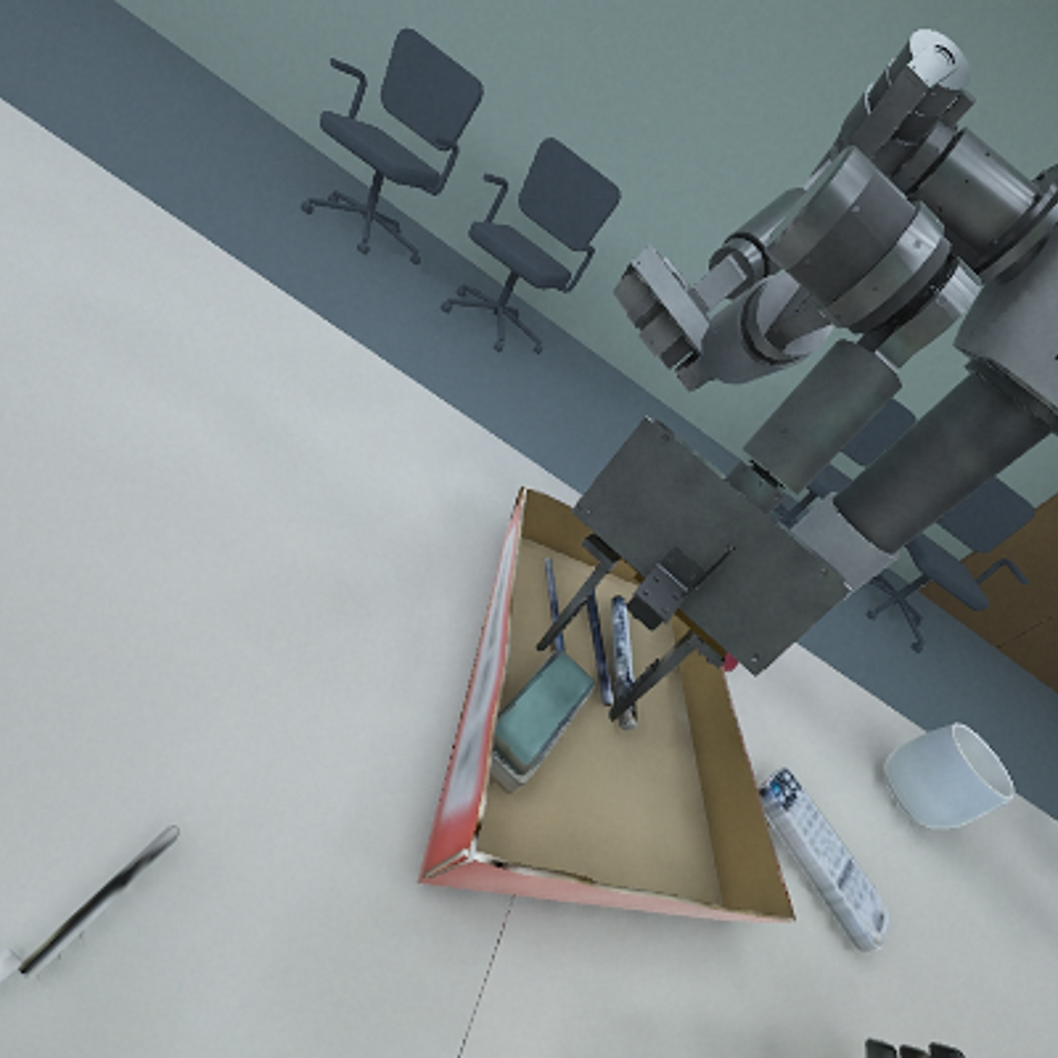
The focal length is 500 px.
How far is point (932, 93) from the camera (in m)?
0.56
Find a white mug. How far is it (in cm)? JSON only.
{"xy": [969, 786], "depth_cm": 52.7}
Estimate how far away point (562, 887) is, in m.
0.28
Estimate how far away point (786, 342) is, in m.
0.36
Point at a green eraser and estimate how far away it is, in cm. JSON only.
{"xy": [527, 726], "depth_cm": 35.7}
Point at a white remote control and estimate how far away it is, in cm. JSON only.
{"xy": [839, 876], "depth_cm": 43.0}
